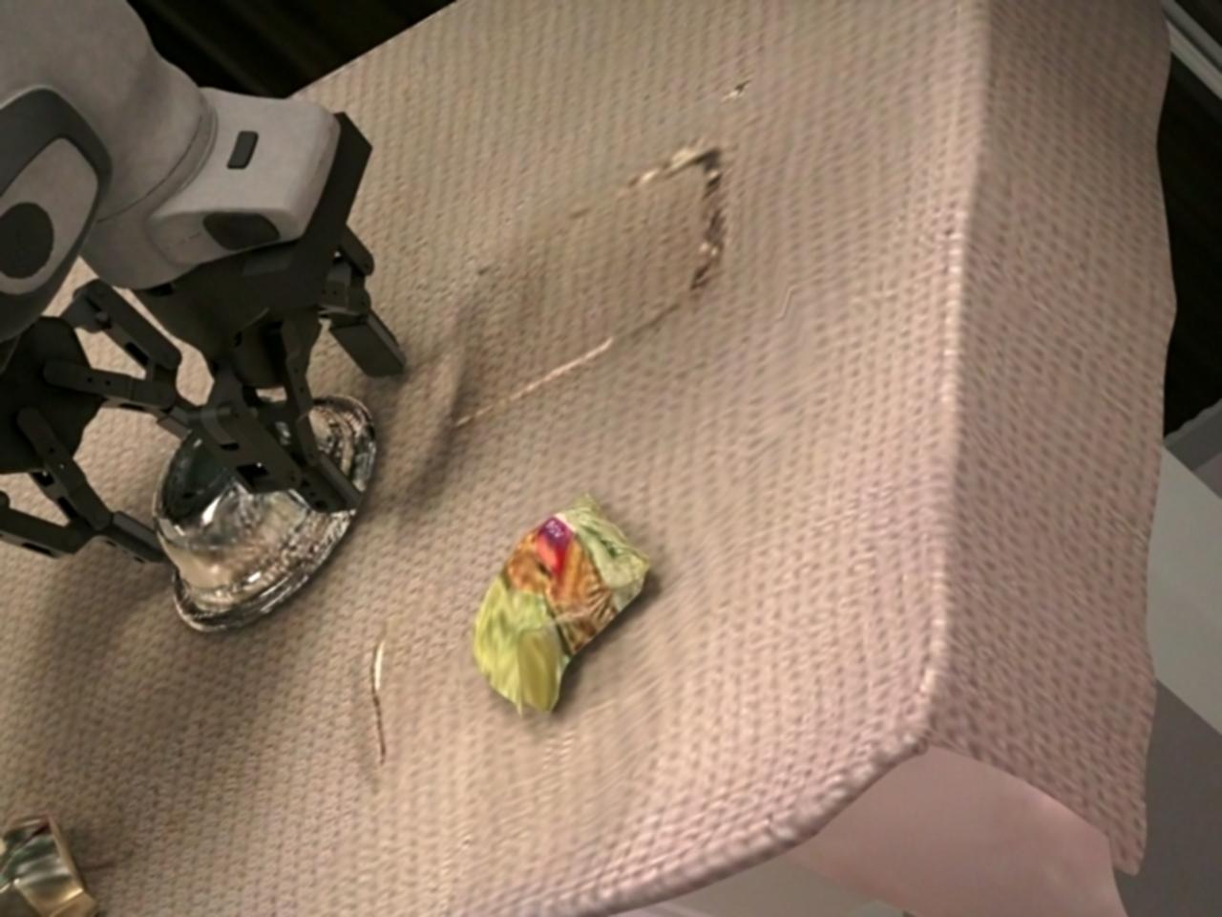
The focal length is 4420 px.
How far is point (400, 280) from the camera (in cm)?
215.1
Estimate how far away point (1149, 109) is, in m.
2.033
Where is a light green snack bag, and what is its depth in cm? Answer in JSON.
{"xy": [525, 656], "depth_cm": 184.0}
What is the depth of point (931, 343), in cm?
182.7
